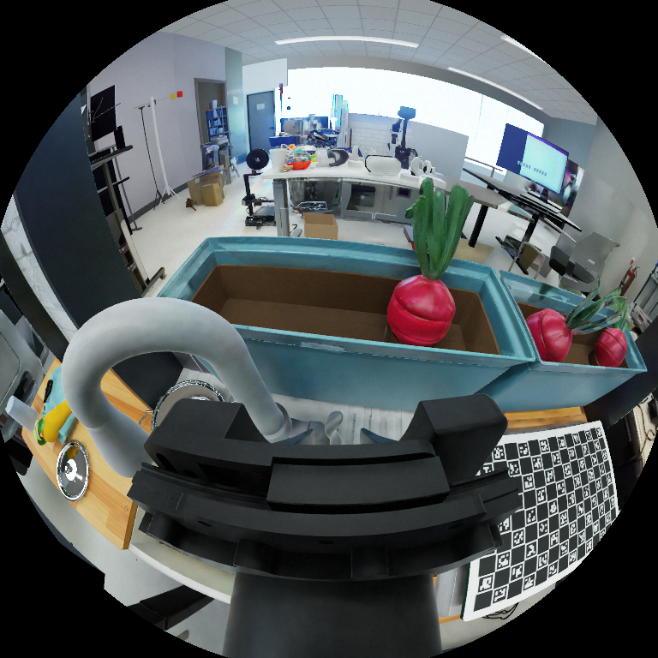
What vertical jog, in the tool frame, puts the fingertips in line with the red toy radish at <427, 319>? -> 7.3 centimetres up
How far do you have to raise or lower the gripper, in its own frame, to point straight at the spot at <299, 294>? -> 6.6 centimetres up
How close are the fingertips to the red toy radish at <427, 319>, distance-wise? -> 9.6 centimetres
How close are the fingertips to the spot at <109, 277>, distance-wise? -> 23.9 centimetres
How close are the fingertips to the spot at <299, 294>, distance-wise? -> 12.2 centimetres
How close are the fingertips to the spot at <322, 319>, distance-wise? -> 9.9 centimetres
